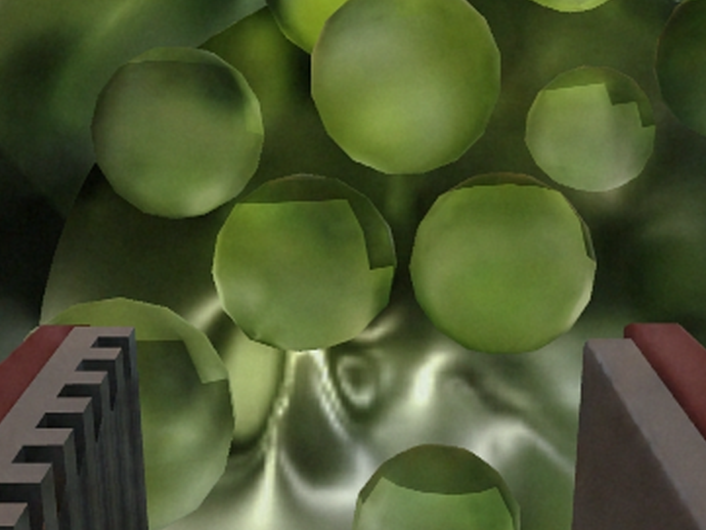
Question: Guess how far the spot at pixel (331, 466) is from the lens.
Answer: 13.4 cm.

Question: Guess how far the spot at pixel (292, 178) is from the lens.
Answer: 14.1 cm.

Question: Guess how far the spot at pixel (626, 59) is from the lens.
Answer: 15.8 cm.

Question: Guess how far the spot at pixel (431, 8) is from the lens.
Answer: 13.7 cm.

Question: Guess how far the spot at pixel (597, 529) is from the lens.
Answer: 6.7 cm.

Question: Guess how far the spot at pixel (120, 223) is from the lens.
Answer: 15.6 cm.

